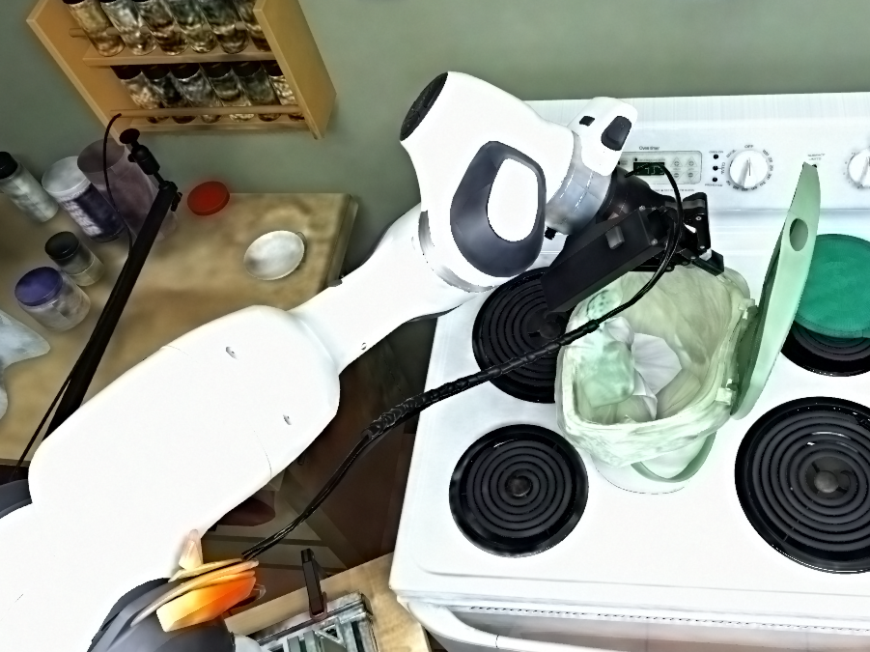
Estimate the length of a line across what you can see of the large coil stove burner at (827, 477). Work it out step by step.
Physical size ≈ 19.2 cm
Opposite edges: (815, 410), (841, 551)
Size in the image = √((841 - 815)² + (551 - 410)²) = 143 px
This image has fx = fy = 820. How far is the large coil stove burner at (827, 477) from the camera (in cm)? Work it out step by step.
Depth = focal length × physical size / size in the image = 820 × 19.2 / 143 = 110.1 cm
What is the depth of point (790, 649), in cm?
115.5
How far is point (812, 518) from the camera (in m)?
1.043
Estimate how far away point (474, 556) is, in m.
1.073
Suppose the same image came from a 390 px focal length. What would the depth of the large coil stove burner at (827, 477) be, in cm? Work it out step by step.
Depth = focal length × physical size / size in the image = 390 × 19.2 / 143 = 52.4 cm
